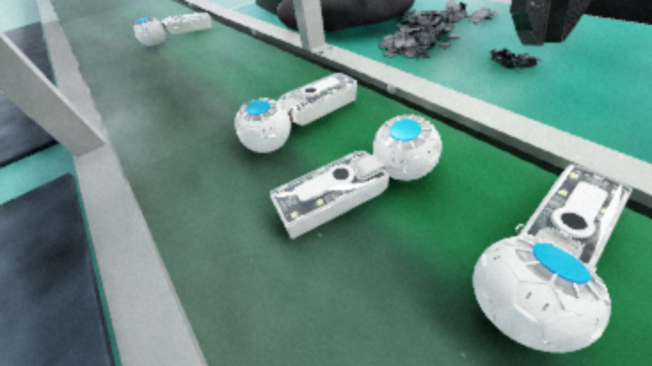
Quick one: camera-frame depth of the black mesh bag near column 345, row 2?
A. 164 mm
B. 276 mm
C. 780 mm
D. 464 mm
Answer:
D
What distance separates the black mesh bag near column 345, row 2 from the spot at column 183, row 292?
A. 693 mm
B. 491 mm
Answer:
B
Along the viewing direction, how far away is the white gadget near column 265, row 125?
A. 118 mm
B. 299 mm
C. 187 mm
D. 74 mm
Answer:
B
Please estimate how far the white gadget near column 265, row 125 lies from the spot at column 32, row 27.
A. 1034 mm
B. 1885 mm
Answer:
A
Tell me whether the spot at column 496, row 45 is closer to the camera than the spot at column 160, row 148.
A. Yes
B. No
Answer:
B
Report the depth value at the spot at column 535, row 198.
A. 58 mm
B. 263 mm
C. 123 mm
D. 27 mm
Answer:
B
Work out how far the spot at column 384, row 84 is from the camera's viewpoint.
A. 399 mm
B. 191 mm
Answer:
A
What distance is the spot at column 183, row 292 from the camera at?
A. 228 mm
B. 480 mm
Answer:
A
